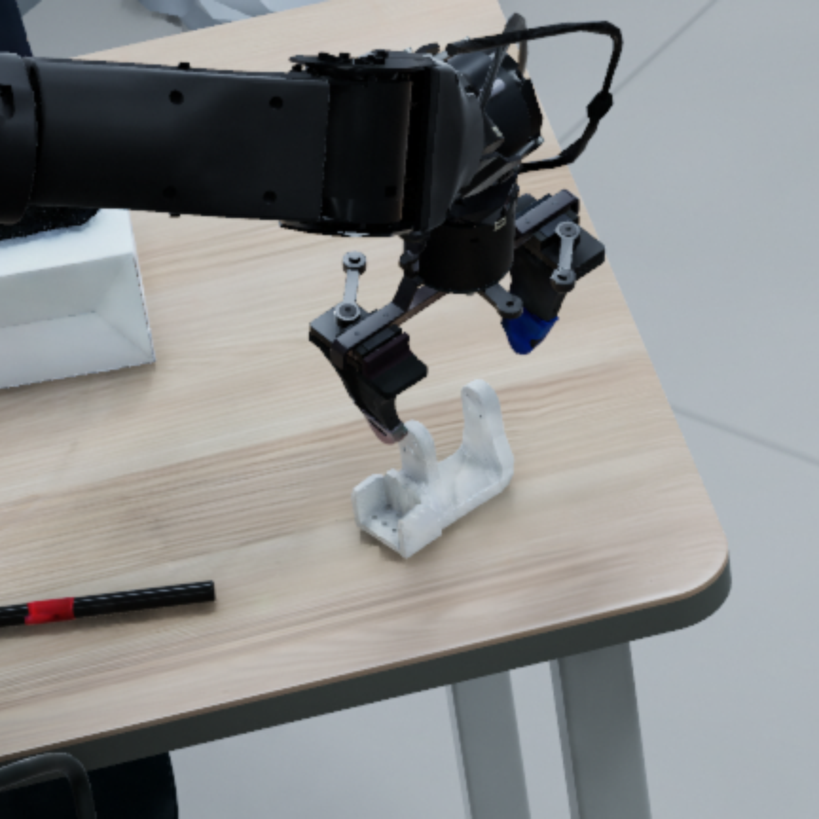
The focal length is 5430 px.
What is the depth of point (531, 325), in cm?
287.6
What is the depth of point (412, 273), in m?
2.765
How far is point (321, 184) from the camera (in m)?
2.473
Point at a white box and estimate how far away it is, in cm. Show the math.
Position in the image: (23, 285)
Endpoints: (30, 235), (54, 378)
Apparent size = √((54 − 30)² + (378 − 235)²) = 145 px
Real size ≈ 8.4 cm
Depth = focal length × real size ÷ apparent size = 5430 × 8.4 ÷ 145 = 314.6 cm
